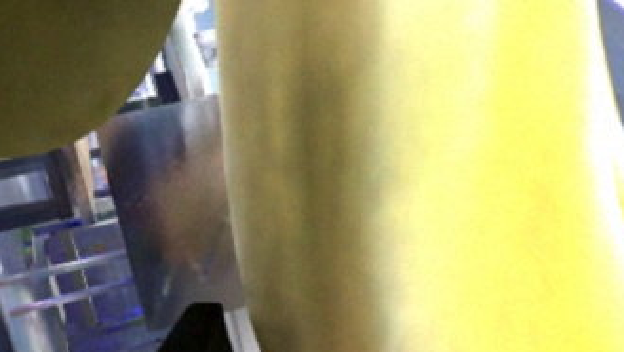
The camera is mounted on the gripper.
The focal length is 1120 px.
If you measured from the camera, would the point at (210,328) or the point at (541,195) be closer? Answer: The point at (210,328).
distance from the point at (569,244) to the point at (223,65) (centimetres)? Answer: 15.8 centimeters.
From the camera, how far is the point at (491,73) (centimetres)? Answer: 19.7 centimeters.
What's the depth to the point at (223,65) (centimetres)? Answer: 7.4 centimeters.
